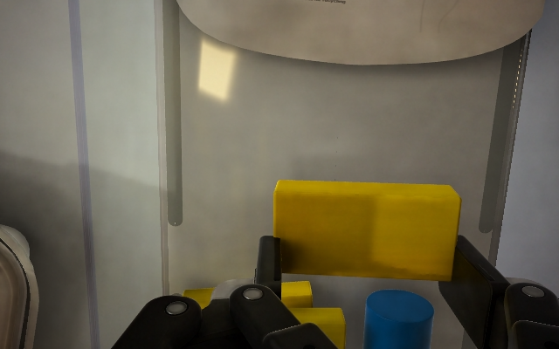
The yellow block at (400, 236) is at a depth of 6 in.
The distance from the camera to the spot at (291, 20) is 7 in.
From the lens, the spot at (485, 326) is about 5 in away.
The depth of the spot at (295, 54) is 8 in.
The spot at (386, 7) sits 7 in from the camera.
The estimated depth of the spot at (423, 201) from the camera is 6 in.
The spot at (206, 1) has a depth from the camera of 7 in.
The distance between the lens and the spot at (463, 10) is 7 in.
